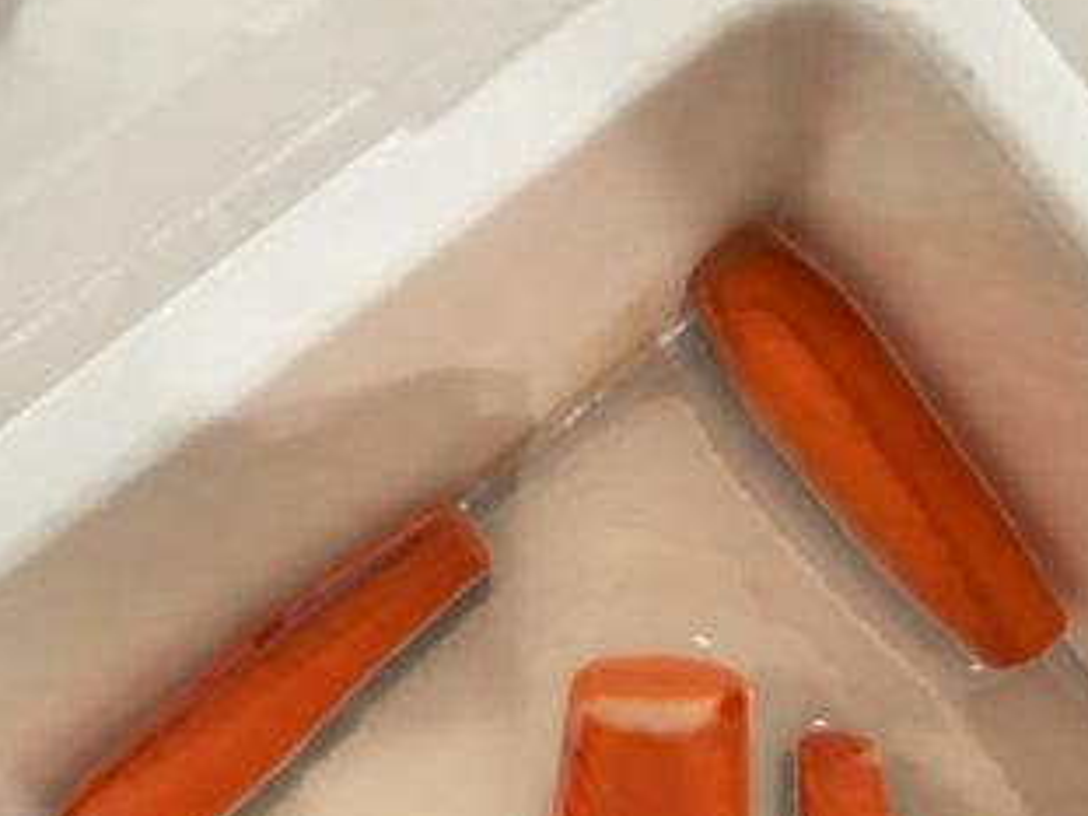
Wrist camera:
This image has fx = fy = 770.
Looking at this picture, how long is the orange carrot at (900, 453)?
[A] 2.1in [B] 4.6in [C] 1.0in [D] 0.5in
B
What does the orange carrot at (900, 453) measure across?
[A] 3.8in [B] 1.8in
B
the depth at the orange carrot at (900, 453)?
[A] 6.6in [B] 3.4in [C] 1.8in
A
